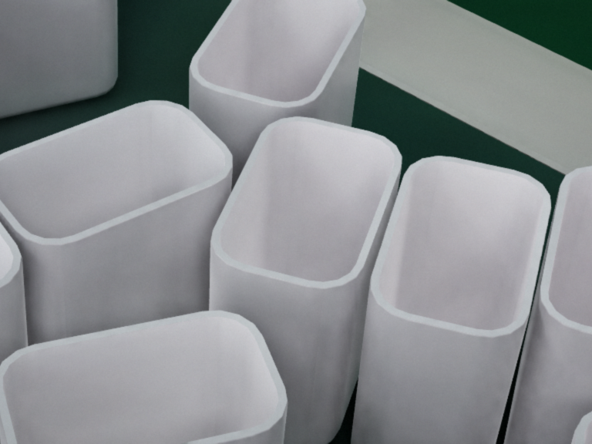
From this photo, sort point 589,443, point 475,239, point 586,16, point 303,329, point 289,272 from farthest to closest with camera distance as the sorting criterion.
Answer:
point 586,16
point 289,272
point 475,239
point 303,329
point 589,443

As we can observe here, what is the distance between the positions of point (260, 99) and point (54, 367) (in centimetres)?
7.4

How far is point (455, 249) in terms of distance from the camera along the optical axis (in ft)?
0.96

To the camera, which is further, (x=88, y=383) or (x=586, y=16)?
(x=586, y=16)

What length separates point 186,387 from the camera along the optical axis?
0.26 meters

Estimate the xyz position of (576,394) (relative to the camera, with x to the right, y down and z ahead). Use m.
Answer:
(0.048, 0.030, 0.261)

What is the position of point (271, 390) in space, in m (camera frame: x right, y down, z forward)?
(-0.004, 0.027, 0.239)

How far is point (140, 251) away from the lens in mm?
271

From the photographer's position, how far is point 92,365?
0.807 ft

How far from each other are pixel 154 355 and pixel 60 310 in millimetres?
28

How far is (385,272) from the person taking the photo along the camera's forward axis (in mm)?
263

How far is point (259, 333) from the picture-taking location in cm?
24.5

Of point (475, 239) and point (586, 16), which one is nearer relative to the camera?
point (475, 239)

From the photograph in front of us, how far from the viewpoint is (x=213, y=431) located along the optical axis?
10.51 inches

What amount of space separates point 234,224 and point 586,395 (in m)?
0.07

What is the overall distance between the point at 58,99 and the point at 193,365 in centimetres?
12.0

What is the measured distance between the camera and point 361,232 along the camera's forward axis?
300 mm
